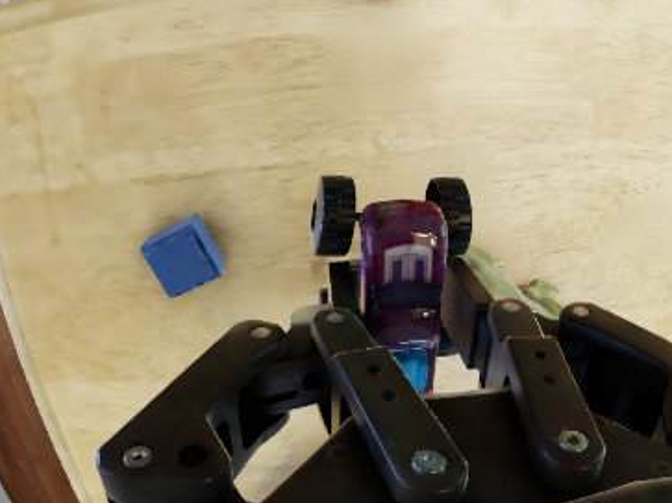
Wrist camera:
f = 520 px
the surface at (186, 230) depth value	25.2 cm
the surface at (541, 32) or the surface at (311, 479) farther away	the surface at (541, 32)
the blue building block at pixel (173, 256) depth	25.1 cm
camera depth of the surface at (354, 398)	9.2 cm
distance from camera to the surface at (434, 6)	24.2 cm
